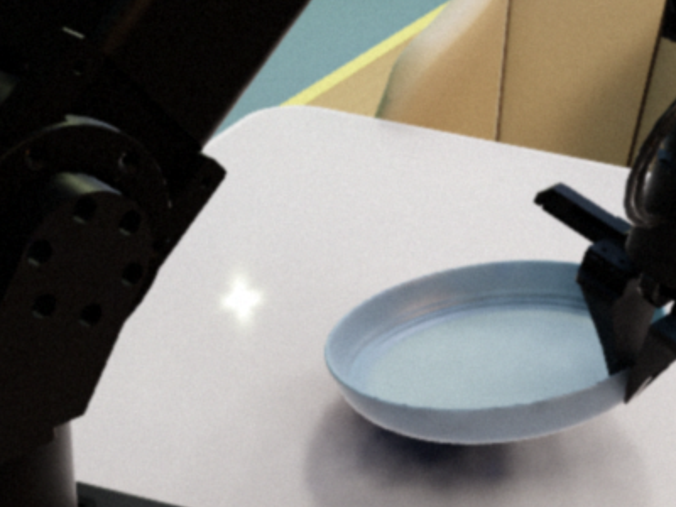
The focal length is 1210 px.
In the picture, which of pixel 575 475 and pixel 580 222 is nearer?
pixel 580 222

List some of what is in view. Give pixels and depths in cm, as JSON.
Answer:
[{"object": "light blue plate", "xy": [536, 335], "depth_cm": 78.0}]

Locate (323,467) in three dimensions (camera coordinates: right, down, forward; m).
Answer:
(-0.009, 0.128, 0.725)

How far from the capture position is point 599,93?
1350 millimetres

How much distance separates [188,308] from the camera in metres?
0.890

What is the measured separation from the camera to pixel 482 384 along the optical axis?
0.730m

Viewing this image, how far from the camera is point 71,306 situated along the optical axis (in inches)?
10.90

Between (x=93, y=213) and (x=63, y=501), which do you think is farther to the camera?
(x=63, y=501)

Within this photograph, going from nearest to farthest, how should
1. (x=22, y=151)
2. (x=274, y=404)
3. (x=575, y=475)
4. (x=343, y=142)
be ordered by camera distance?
1. (x=22, y=151)
2. (x=575, y=475)
3. (x=274, y=404)
4. (x=343, y=142)

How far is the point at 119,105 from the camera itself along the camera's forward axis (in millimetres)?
285

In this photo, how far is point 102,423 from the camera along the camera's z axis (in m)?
0.765

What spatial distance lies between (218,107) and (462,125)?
1.029 meters

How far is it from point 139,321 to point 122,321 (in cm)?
59.1

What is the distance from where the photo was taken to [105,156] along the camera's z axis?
27.9 centimetres

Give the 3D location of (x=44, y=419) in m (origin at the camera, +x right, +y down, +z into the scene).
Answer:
(-0.068, 0.039, 0.284)

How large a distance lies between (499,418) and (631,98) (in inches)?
31.52

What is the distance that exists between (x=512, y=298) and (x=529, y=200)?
24.8 centimetres

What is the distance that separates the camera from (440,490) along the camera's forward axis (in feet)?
2.315
